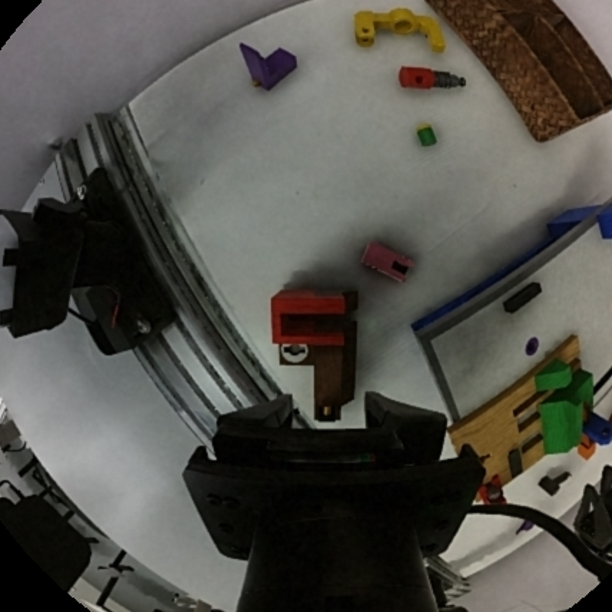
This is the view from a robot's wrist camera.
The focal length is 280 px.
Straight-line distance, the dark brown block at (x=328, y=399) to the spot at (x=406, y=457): 0.136 meters.
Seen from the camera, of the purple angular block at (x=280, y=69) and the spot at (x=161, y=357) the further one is the spot at (x=161, y=357).
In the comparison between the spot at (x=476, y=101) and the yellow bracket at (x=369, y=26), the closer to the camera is the yellow bracket at (x=369, y=26).
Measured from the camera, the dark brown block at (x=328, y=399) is 0.234 meters away.
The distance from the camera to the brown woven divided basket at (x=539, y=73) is 0.136 meters.
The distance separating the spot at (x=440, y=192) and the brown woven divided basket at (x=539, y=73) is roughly 0.191 meters.
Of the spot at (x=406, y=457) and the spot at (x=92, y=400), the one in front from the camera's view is the spot at (x=406, y=457).
